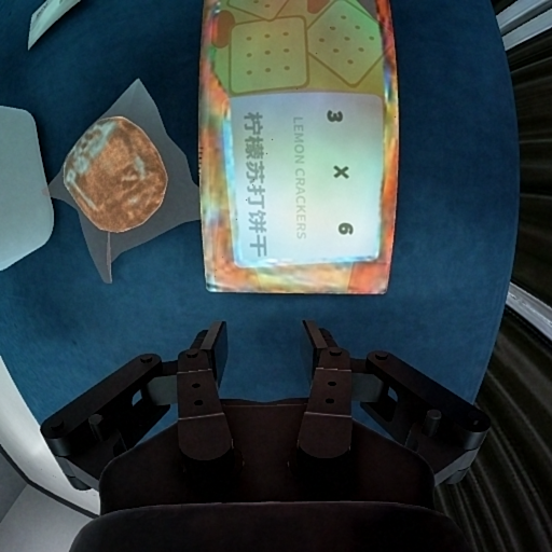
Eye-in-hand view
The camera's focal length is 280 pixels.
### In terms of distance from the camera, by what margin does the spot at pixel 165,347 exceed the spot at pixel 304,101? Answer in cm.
10.5

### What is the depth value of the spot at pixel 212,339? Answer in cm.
12.7

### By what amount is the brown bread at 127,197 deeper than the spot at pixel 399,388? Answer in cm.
6.6

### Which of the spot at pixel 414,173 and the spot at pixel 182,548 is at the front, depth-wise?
spot at pixel 182,548

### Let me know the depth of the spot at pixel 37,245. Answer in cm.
17.4

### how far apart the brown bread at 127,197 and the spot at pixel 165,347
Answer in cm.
12.5

